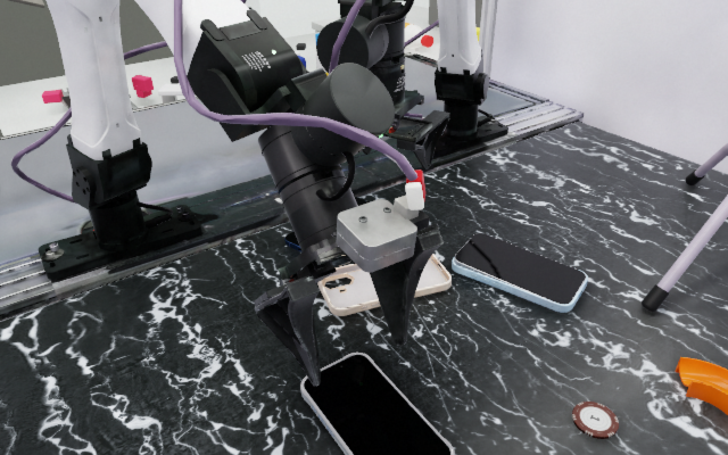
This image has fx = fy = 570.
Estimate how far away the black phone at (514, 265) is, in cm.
67.2
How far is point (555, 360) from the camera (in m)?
0.574
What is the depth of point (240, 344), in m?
0.601
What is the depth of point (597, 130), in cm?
108.0
